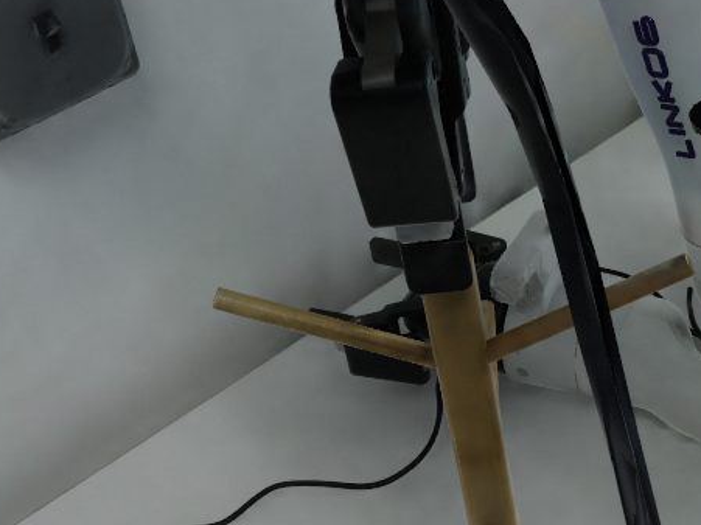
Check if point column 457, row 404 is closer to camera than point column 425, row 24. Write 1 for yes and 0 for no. 0
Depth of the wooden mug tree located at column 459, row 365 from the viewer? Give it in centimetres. 51.6cm
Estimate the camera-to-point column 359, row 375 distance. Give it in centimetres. 96.0cm
